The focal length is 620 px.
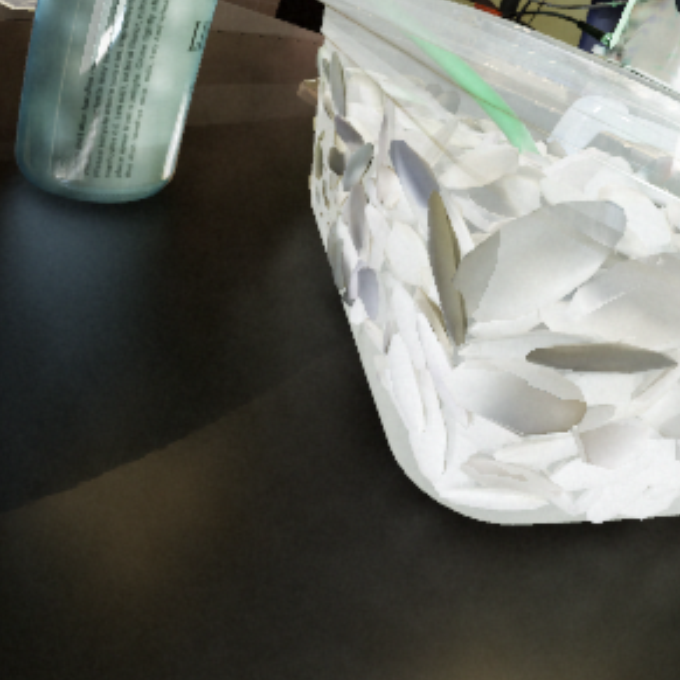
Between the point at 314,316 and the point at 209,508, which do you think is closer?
the point at 209,508

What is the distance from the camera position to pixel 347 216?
130 mm

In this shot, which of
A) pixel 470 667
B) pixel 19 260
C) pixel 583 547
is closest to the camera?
pixel 470 667

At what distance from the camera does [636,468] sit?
8.9 cm

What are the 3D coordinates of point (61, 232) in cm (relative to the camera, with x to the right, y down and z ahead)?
(-6.6, -2.4, 13.6)

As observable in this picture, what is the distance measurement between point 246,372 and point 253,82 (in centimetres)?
26.5

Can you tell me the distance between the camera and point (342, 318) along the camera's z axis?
141mm

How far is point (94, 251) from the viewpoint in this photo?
13.4 cm

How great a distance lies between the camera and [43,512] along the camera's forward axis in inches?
2.98

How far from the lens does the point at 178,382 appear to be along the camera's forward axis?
10.7 centimetres

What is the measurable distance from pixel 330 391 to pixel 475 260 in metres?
0.055

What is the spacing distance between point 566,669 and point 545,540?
0.085 feet

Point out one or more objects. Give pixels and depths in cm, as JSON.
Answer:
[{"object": "clear plastic box", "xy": [585, 164], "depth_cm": 5.5}]

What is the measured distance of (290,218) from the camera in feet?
0.594

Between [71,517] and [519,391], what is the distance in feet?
0.202

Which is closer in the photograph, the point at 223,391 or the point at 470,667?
the point at 470,667

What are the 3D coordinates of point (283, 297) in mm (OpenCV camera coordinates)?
(-13, -10, 141)

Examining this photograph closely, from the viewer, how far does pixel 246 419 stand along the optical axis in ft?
0.342
